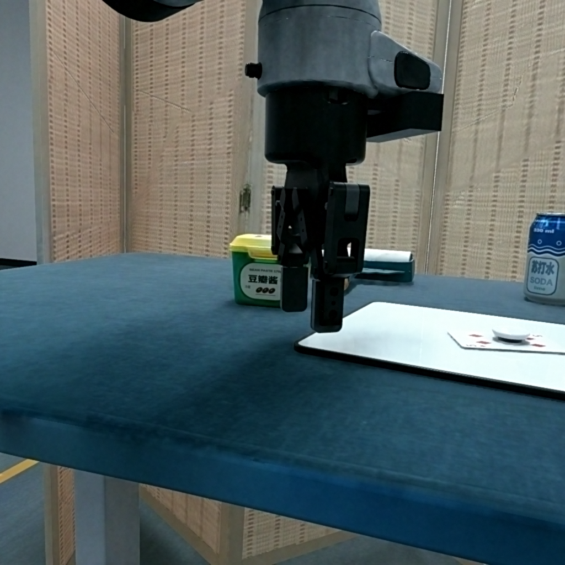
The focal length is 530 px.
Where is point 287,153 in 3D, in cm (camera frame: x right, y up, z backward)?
(0.4, 8.9, -36.1)

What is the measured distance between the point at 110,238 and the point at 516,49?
1003 millimetres

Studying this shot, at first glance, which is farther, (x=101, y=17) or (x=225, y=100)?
(x=101, y=17)

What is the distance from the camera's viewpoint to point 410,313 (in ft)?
1.805

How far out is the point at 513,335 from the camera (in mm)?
430

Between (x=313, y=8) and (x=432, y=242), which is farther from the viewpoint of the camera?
(x=432, y=242)

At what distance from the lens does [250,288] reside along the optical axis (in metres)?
0.572

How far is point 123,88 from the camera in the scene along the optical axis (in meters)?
1.342

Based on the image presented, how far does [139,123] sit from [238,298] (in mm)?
904

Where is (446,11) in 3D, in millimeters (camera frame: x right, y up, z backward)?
(374, 618, -1197)

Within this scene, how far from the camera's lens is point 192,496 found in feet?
4.115

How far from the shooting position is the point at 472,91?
1.163 metres

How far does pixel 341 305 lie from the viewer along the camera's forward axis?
1.204 feet

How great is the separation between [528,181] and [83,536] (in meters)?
0.998

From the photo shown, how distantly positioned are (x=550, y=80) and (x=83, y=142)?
0.948m

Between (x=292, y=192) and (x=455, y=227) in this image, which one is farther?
(x=455, y=227)

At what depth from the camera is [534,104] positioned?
1.037 metres
